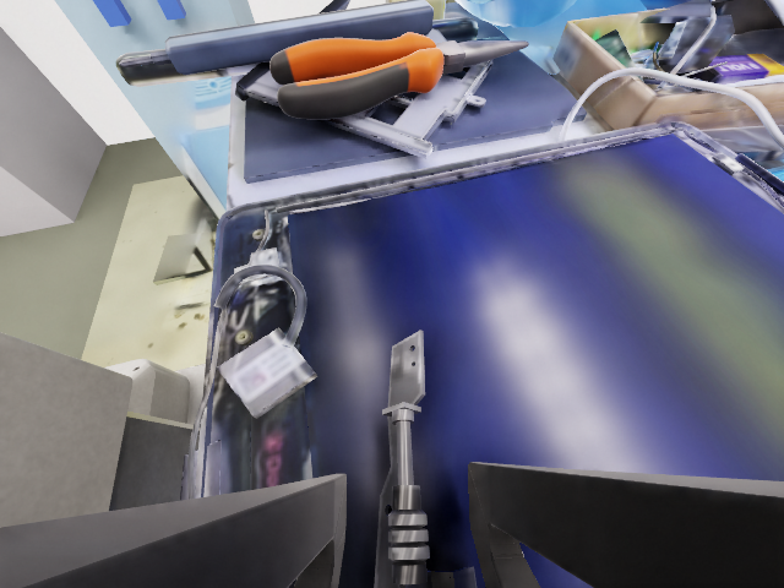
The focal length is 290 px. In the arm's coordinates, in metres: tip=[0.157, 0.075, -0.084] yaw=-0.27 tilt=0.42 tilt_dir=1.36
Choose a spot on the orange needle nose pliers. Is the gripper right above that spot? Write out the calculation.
Orange needle nose pliers: at (303, 86)
Spot straight below the gripper: (406, 496)
Offset right in the image: about -0.051 m
Offset up in the image: about 0.180 m
Image right, in the arm's axes = (cos(yaw), sin(yaw)) = (cos(-0.27), sin(-0.27)) = (0.964, -0.267)
Image up, in the arm's axes = (-sin(yaw), cos(yaw)) = (0.267, 0.964)
Move = offset right * image right + offset up * image up = -0.051 * (0.964, -0.267) + 0.180 * (0.267, 0.964) = (-0.001, 0.187) m
Goal = tip + move = (0.157, 0.075) + (-0.001, 0.187) = (0.156, 0.262) m
Distance to move = sqrt((-0.001)^2 + 0.187^2) = 0.187 m
Lined up (within 0.02 m)? 0.187 >= 0.02, so no
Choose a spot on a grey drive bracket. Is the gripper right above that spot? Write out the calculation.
Grey drive bracket: at (412, 128)
Spot straight below the gripper: (406, 496)
Offset right in the image: about 0.008 m
Offset up in the image: about 0.178 m
Image right, in the arm's axes = (cos(yaw), sin(yaw)) = (cos(-0.27), sin(-0.27)) = (0.964, -0.267)
Image up, in the arm's axes = (-sin(yaw), cos(yaw)) = (0.267, 0.964)
Move = offset right * image right + offset up * image up = 0.008 * (0.964, -0.267) + 0.178 * (0.267, 0.964) = (0.055, 0.169) m
Goal = tip + move = (0.157, 0.075) + (0.055, 0.169) = (0.212, 0.244) m
Distance to move = sqrt(0.055^2 + 0.169^2) = 0.178 m
Lined up (within 0.02 m)? 0.178 >= 0.02, so no
